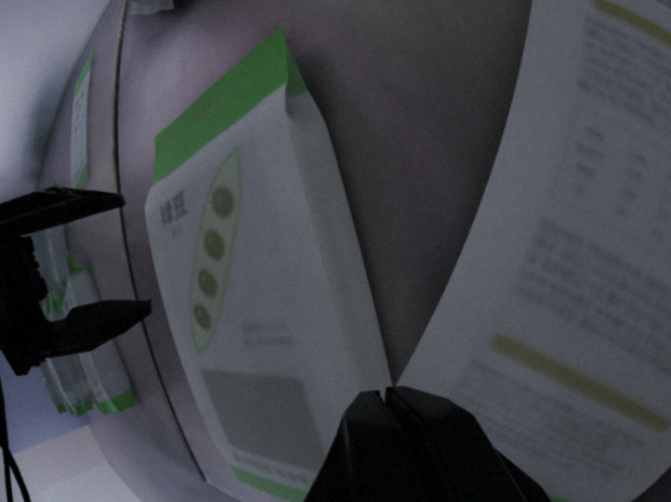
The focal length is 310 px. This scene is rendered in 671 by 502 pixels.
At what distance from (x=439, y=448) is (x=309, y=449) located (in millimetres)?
125

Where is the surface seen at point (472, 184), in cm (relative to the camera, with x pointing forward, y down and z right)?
(11.3, -2.7, 5.5)

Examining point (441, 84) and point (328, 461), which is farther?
point (441, 84)

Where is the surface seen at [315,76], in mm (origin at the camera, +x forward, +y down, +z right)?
(142, -91, -10)

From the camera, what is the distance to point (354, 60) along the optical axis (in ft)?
0.426

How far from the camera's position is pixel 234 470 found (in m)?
0.181

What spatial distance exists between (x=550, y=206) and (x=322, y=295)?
84mm

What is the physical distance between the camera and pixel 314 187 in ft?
0.418

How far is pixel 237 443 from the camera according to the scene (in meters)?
0.161

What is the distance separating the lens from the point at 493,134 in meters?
0.105

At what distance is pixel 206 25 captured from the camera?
181 millimetres

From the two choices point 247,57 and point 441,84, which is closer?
point 441,84

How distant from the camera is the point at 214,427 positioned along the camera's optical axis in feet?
0.567

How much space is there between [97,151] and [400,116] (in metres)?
0.420

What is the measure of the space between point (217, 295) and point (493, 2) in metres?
0.194

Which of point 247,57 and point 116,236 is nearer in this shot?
point 247,57

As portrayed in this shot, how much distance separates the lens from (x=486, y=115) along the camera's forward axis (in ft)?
0.346
